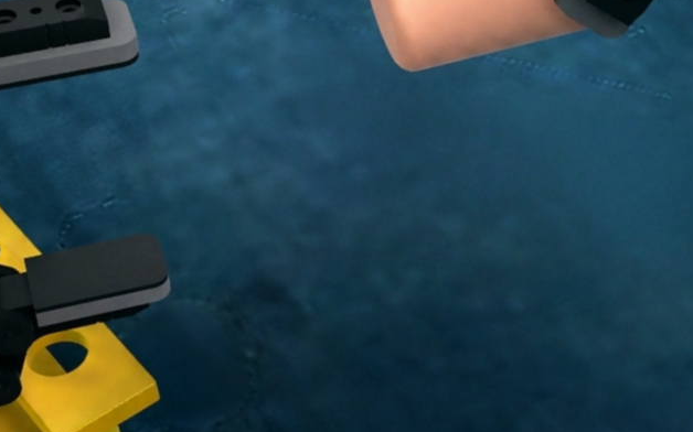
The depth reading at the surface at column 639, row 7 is 447 millimeters.
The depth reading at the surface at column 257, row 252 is 756 millimeters.
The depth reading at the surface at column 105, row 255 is 497 millimeters.
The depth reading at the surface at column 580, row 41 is 839 millimeters.
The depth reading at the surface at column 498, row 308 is 723 millimeters.
